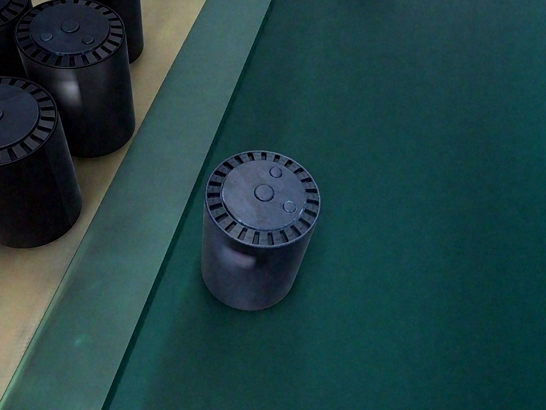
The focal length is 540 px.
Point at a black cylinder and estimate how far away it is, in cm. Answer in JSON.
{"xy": [243, 273], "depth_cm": 29.1}
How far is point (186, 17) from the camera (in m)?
0.457
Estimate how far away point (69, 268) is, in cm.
32.2
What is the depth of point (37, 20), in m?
0.311
